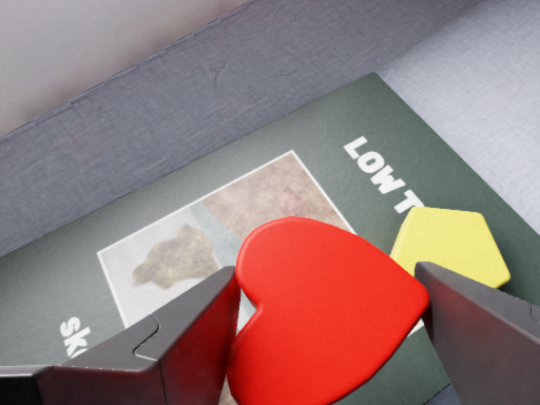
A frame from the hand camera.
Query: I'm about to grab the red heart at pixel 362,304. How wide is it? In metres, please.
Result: I'd estimate 0.044 m.
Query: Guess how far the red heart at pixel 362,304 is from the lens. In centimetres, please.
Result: That's 9.4 cm.
